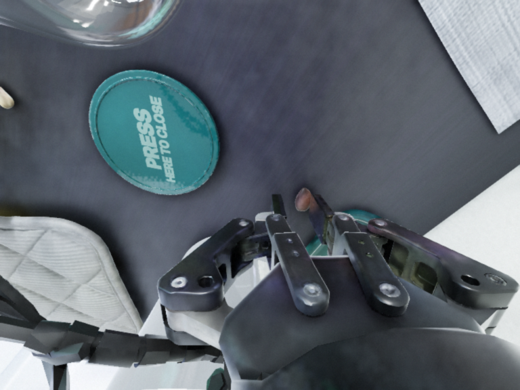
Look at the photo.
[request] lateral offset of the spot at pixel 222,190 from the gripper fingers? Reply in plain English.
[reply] Roughly 2.3 in left.
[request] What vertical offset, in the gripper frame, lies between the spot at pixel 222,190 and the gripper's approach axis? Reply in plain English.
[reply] Jog 0.3 in up.
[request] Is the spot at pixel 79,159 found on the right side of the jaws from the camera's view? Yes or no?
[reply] no
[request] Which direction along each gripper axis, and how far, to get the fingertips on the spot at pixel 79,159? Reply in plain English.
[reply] It's 6.5 in left, 1.4 in up and 0.5 in forward in the gripper's frame.
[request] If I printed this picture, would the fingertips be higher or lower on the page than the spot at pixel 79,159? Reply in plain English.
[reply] The fingertips are lower in the picture.
